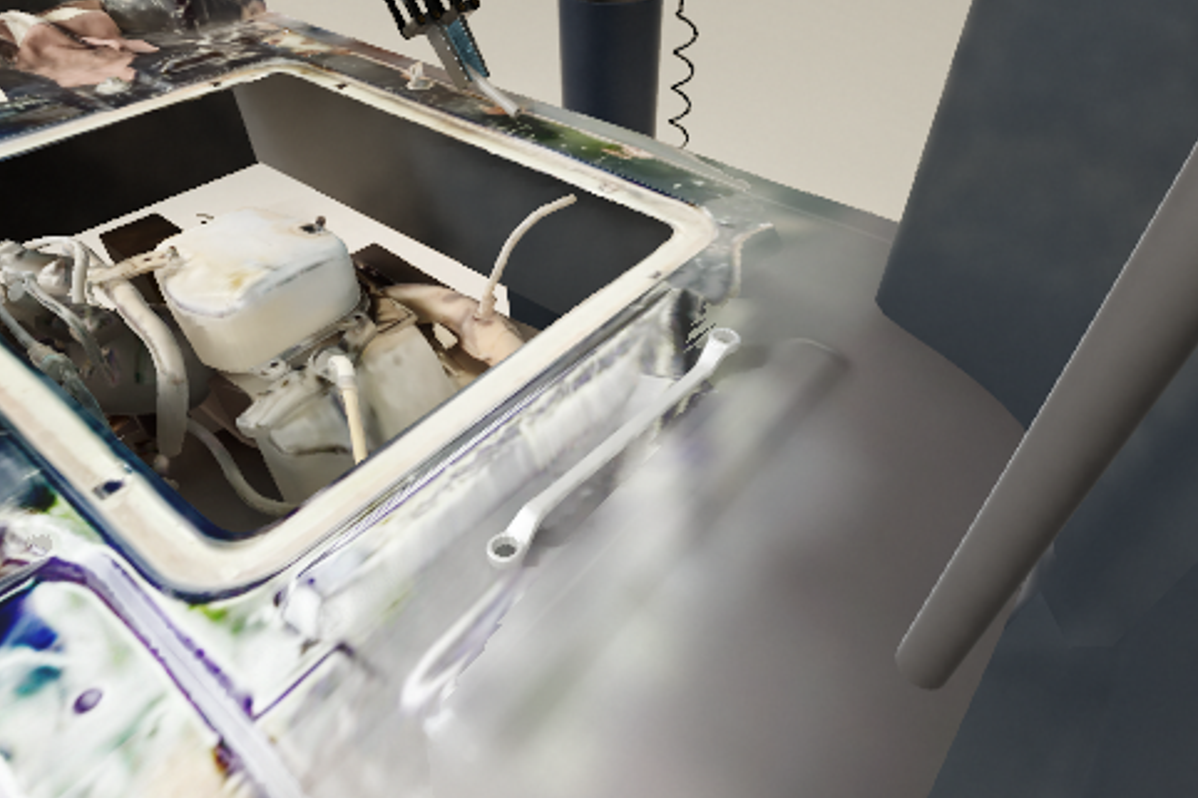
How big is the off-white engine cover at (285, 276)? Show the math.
Actual size ~ 16.6 cm
Edge pixels: (181, 329), (347, 246)
Size in pixels = sqrt((347 - 181)**2 + (329 - 246)**2) = 186 px
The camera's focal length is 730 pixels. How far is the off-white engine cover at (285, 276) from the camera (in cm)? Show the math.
Distance = focal length * actual size / size in pixels = 730 * 16.6 / 186 = 65.2 cm
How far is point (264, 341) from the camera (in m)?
0.672
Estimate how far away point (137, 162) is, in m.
1.136
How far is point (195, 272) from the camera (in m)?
0.664
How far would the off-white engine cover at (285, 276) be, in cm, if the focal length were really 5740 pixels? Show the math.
Distance = focal length * actual size / size in pixels = 5740 * 16.6 / 186 = 512.3 cm
